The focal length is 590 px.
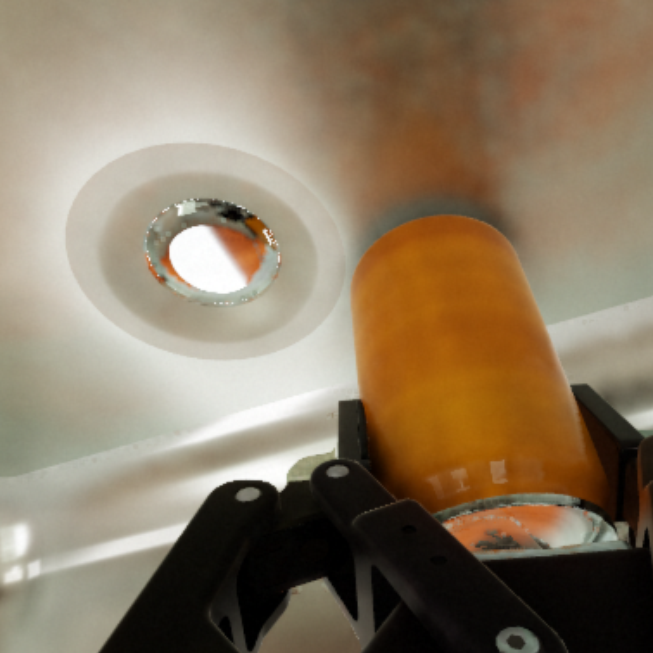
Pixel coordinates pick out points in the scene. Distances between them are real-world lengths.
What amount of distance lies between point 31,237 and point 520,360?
0.496 ft

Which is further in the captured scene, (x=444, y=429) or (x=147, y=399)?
(x=147, y=399)

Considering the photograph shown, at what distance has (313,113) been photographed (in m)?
0.165

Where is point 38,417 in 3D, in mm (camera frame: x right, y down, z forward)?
(-119, 39, 252)

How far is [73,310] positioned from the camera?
0.698 ft

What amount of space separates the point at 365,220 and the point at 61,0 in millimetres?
94

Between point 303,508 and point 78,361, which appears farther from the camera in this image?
point 78,361

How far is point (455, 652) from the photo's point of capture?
0.070 m

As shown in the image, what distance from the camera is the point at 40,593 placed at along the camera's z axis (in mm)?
284

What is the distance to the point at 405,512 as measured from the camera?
9.6 cm

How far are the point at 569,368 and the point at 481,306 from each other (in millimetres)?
101

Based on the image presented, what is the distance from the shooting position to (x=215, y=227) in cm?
19.7

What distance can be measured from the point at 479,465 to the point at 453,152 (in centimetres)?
9.6

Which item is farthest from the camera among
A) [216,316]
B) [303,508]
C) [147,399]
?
[147,399]

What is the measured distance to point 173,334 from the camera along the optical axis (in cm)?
22.4

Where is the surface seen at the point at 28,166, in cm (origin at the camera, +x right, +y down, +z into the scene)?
(-8.3, -4.4, 17.5)

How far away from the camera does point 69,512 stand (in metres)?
0.289

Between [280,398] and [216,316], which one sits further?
[280,398]

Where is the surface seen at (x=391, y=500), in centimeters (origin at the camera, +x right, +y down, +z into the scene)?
(1.2, 3.3, 10.7)

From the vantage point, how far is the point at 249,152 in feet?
0.570

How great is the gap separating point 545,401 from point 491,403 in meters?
0.013

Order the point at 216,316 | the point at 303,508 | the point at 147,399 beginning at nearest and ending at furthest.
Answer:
the point at 303,508
the point at 216,316
the point at 147,399

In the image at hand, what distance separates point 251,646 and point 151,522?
189 millimetres
